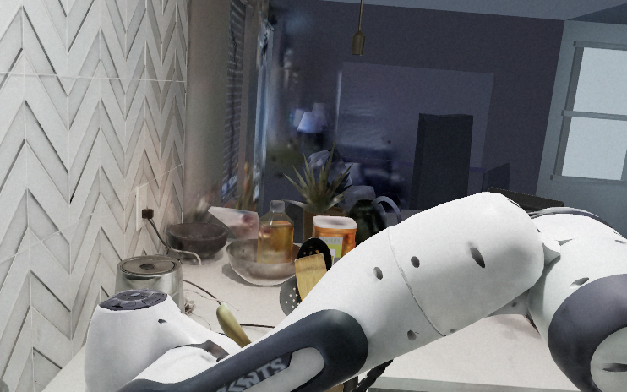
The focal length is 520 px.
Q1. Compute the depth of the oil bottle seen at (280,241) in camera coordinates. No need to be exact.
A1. 1.61 m

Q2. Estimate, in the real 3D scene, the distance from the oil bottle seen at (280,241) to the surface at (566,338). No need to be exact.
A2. 1.26 m

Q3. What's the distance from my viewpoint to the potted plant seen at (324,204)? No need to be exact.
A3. 1.91 m

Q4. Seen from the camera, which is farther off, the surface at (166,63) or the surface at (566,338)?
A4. The surface at (166,63)

